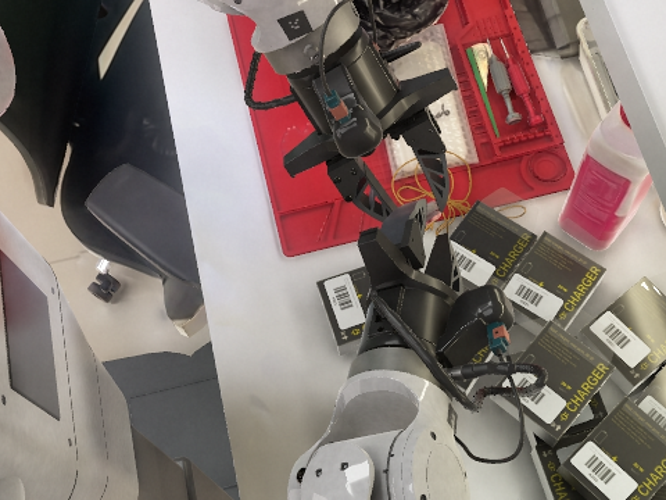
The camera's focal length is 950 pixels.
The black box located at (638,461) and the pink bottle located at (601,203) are 9.5 inches apart.
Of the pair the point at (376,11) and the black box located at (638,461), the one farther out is the point at (376,11).
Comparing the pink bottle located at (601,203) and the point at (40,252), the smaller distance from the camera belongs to the pink bottle located at (601,203).
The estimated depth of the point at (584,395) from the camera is 34.7 inches.
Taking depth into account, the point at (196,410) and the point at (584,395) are 40.9 inches apart.
